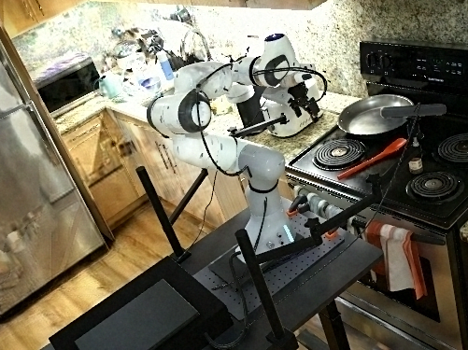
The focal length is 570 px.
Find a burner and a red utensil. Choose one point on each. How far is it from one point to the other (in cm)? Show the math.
Burner: pixel (432, 188), depth ~ 193.2 cm
Red utensil: pixel (388, 151), depth ~ 219.4 cm
Difference across the image ~ 14.8 cm
Depth difference = 219.4 - 193.2 = 26.2 cm
Total distance = sqrt(difference across the image**2 + depth difference**2) = sqrt(14.8**2 + 26.2**2) = 30.1 cm
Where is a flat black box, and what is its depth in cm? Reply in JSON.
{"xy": [149, 315], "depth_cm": 177.2}
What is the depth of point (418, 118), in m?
1.590
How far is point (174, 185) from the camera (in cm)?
369.1
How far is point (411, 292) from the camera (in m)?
2.147
